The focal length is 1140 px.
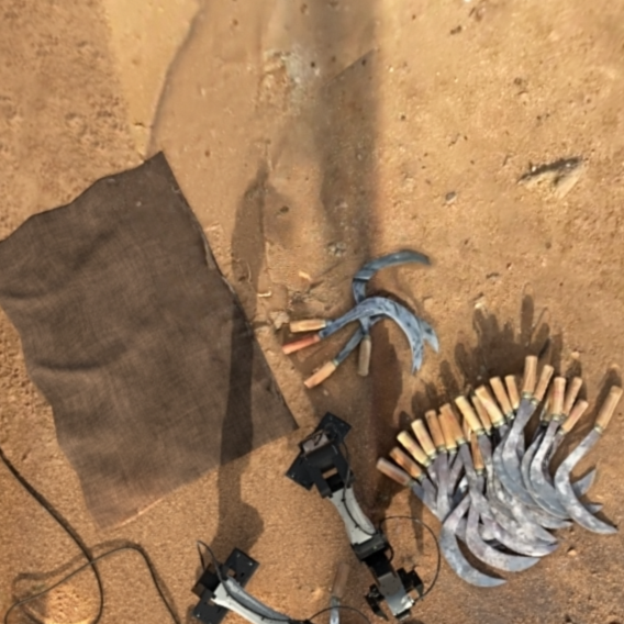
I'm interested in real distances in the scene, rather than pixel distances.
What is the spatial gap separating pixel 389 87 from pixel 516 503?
4.257 feet

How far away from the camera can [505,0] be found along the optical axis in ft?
11.364

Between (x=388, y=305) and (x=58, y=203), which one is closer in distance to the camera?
(x=388, y=305)

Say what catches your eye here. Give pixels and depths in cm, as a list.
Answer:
- finished sickle (367, 303): 318.2 cm
- brown mat (97, 274): 334.3 cm

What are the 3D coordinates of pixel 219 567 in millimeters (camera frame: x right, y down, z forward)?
(-206, 565, 2488)

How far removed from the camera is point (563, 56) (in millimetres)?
3369

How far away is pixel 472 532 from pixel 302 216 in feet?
3.393

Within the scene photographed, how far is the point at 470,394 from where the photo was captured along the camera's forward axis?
3.046 metres

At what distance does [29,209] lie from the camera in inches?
136.14

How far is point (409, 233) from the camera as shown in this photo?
3.250 m

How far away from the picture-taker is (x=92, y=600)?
3.008m

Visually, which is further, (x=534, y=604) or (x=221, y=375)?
(x=221, y=375)

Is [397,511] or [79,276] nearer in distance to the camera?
[397,511]

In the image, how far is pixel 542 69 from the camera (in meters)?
3.363

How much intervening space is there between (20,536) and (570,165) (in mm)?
1855

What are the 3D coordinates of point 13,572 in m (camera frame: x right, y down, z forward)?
(-0.814, 0.711, 3.068)

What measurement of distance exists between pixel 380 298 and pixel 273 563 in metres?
0.789

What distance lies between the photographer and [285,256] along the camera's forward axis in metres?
3.281
